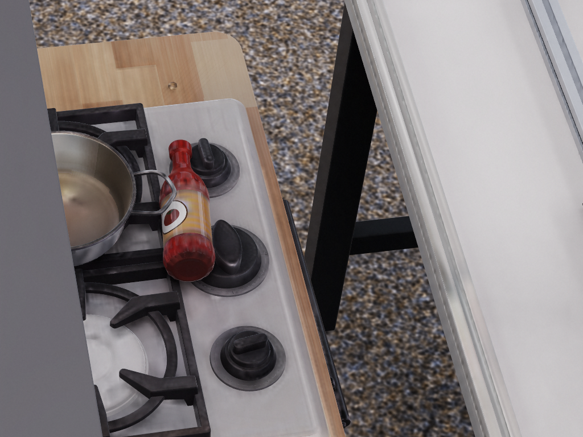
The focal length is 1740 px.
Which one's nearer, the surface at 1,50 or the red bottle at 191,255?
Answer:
the surface at 1,50
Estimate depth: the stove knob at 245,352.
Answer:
approx. 43.7 inches
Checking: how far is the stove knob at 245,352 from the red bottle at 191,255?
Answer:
approx. 2.8 inches
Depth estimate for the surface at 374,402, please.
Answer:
approx. 68.9 inches
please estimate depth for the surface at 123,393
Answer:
approx. 43.0 inches
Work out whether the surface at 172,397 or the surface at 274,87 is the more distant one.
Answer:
the surface at 274,87
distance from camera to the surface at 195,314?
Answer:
approx. 45.0 inches
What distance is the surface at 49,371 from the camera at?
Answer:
approx. 20.0 inches
